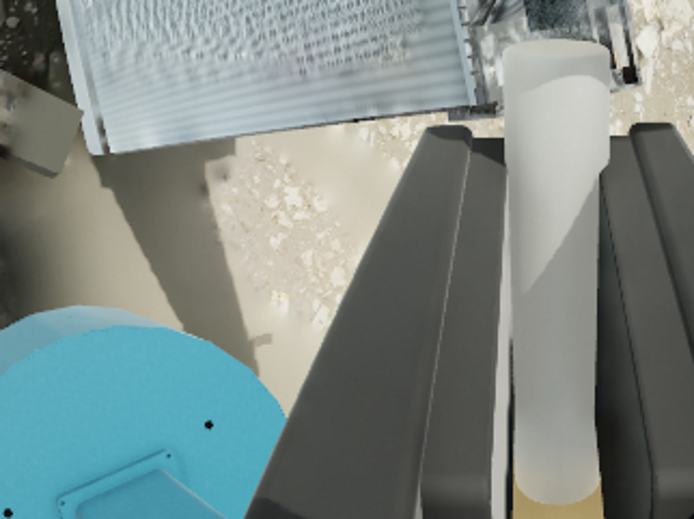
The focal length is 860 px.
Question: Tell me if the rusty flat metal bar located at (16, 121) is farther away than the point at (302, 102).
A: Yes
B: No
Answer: A

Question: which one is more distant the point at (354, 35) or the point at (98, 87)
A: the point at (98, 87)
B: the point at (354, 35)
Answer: A

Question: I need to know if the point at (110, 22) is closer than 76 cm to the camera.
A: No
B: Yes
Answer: A

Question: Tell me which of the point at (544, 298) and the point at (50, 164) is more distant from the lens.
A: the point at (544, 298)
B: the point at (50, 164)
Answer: B

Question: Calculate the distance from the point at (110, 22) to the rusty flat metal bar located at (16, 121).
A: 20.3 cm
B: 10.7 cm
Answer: A

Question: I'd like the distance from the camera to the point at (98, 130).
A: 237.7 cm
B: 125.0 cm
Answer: B

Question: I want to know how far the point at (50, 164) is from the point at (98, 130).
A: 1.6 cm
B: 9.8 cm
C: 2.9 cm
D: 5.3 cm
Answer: B

